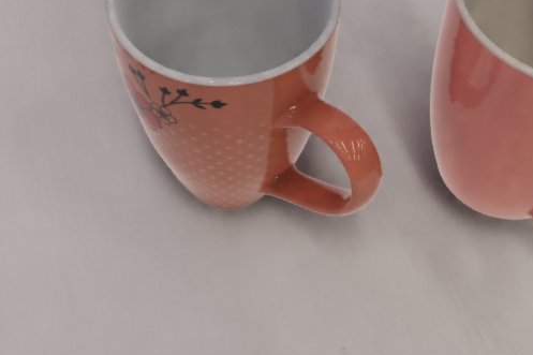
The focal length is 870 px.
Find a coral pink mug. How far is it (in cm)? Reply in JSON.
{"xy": [518, 94], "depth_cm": 28.3}
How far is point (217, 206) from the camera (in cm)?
36.9
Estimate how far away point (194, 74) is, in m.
0.380
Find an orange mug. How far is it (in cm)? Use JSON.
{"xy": [197, 68], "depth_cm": 37.9}
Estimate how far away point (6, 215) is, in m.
0.364
